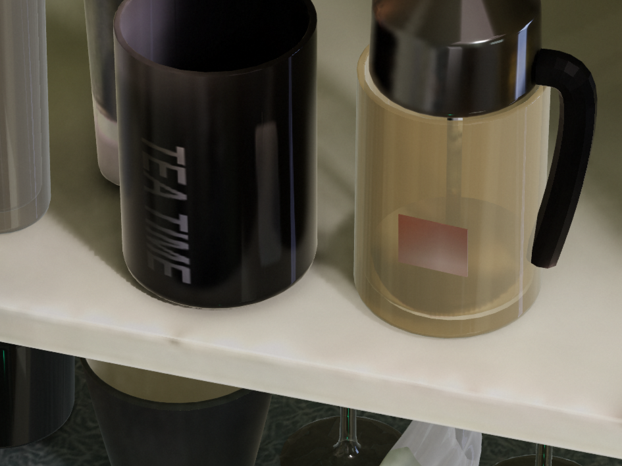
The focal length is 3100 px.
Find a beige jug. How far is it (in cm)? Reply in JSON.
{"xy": [439, 203], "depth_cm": 114.4}
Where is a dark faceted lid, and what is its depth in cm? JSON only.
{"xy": [432, 23], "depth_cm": 111.3}
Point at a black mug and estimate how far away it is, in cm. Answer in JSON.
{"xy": [240, 175], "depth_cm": 116.4}
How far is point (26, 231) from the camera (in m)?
1.249
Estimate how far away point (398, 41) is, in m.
1.120
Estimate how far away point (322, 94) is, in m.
1.326
